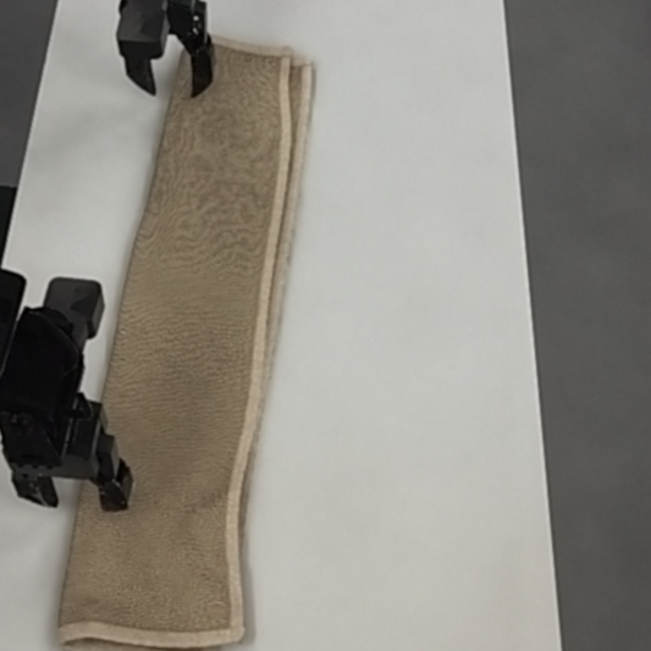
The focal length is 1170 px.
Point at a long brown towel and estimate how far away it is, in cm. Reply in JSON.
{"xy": [117, 586], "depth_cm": 110.2}
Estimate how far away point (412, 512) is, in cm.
118.1
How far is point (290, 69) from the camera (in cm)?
149.9
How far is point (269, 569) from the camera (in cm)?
113.6
